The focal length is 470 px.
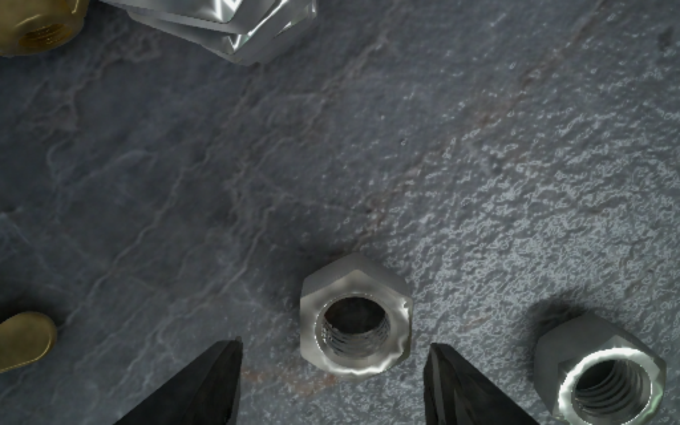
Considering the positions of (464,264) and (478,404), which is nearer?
(478,404)

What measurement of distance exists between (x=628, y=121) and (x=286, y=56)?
7.4 centimetres

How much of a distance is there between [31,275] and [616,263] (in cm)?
13.6

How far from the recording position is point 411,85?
0.098m

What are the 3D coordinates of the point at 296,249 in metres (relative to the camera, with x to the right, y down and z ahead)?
(-0.010, 0.008, 0.108)

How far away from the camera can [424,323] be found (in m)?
0.113

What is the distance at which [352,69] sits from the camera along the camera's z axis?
9.8cm

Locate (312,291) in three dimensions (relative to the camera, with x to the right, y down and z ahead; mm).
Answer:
(-6, 16, 97)

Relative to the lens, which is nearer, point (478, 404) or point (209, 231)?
point (478, 404)

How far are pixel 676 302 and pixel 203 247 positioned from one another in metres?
0.112

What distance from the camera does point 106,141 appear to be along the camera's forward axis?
101 millimetres

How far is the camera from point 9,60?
97mm

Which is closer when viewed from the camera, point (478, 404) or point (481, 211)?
point (478, 404)

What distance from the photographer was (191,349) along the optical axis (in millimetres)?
115

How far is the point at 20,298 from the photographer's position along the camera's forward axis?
11.1cm

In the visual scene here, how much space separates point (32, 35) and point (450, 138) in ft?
0.282

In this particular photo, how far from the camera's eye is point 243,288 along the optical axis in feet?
0.362
